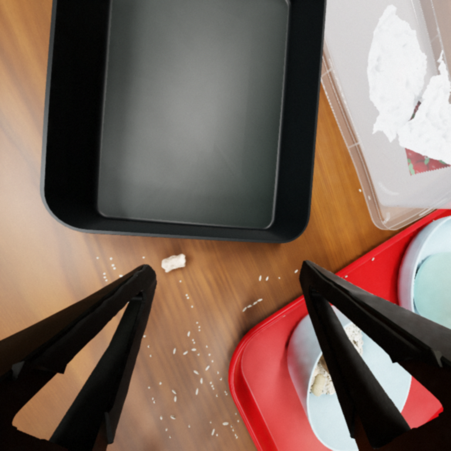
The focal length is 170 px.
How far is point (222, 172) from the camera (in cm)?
16.7
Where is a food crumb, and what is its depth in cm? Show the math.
Location: (174, 259)
Endpoints: (161, 266), (184, 258)
Size in pixels = √((184 − 161)² + (266 − 258)²) = 24 px
Real size ≈ 2.0 cm
Distance = focal length × real size ÷ size in pixels = 170 × 2.0 ÷ 24 = 14.2 cm
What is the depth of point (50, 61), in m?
0.097
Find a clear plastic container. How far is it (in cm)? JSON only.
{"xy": [338, 105], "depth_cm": 18.8}
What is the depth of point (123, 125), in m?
0.144
